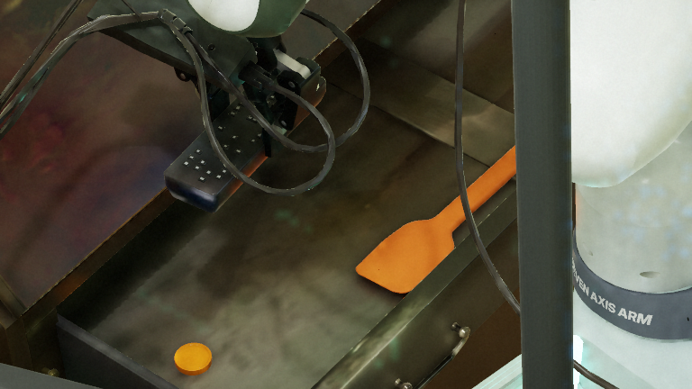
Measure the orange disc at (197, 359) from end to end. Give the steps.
True size ≈ 3.1 cm
Opposite edges: (174, 359), (211, 359)
Size in the image = 211 − 174 = 37 px
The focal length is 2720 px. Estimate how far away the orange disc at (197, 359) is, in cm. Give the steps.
Distance from the camera = focal length × true size ÷ size in the image = 2720 × 3.1 ÷ 37 = 227.9 cm
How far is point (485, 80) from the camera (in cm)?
251.9
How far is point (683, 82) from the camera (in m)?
1.754
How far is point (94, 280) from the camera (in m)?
2.366
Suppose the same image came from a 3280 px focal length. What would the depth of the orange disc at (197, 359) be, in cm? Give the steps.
Distance from the camera = focal length × true size ÷ size in the image = 3280 × 3.1 ÷ 37 = 274.8 cm
